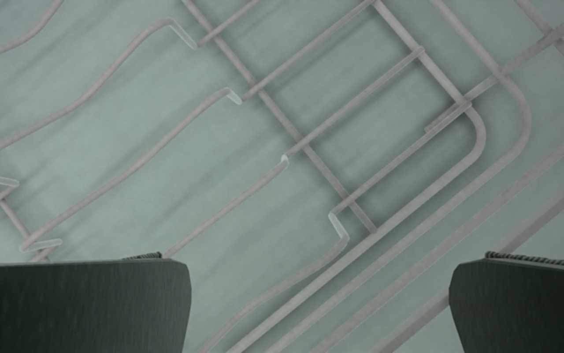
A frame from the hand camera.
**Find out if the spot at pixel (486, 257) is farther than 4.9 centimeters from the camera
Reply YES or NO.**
YES

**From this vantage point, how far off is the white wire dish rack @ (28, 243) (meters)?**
About 0.175 meters

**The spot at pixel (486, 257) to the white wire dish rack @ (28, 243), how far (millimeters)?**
About 134 millimeters

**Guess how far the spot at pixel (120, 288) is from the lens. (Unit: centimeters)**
About 6.7 centimeters

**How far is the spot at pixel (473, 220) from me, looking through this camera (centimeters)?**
About 17.1 centimeters

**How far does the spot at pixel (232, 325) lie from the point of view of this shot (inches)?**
About 7.3 inches

